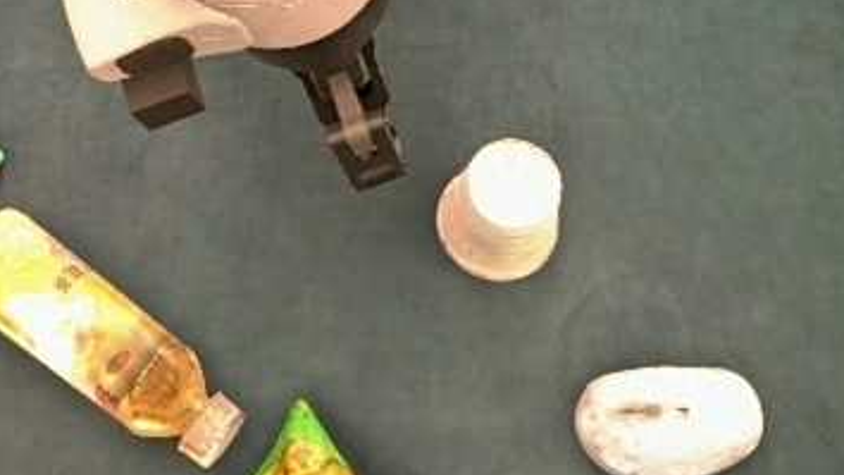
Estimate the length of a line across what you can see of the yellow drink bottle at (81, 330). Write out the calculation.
True span ≈ 5.8 cm
Opposite edges: (51, 369), (115, 288)
Span in the image = √((115 - 51)² + (369 - 288)²) = 103 px
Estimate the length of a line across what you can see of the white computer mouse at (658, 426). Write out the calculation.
True span ≈ 10.4 cm
Opposite edges: (575, 426), (762, 426)
Span in the image = 762 - 575 = 187 px
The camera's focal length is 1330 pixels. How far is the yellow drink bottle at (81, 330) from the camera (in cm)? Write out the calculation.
Distance = focal length × true span / span in the image = 1330 × 5.8 / 103 = 74.9 cm
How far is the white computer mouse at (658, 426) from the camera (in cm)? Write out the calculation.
Distance = focal length × true span / span in the image = 1330 × 10.4 / 187 = 74.0 cm
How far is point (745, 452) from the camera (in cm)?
75.7
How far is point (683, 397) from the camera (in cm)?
75.2
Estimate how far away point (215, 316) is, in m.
0.819
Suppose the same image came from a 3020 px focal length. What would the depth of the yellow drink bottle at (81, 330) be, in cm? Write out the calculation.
Distance = focal length × true span / span in the image = 3020 × 5.8 / 103 = 170.1 cm
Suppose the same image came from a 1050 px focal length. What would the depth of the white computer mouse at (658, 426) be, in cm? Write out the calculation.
Distance = focal length × true span / span in the image = 1050 × 10.4 / 187 = 58.4 cm
